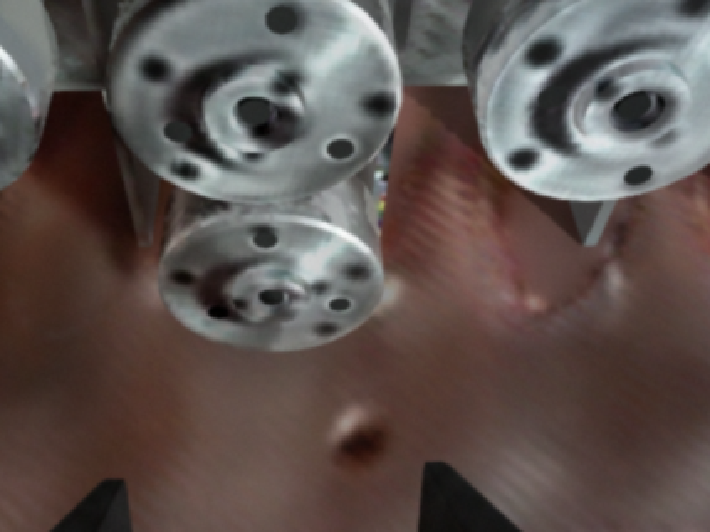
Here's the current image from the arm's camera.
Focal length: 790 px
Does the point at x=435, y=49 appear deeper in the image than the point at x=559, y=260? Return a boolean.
false
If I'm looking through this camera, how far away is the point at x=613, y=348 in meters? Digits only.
0.159
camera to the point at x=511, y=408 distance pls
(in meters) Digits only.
0.150
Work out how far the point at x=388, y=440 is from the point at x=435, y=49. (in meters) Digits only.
0.070
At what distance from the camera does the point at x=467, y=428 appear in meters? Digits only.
0.147
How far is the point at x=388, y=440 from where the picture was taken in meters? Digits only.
0.144
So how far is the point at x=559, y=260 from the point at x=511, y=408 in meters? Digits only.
0.038
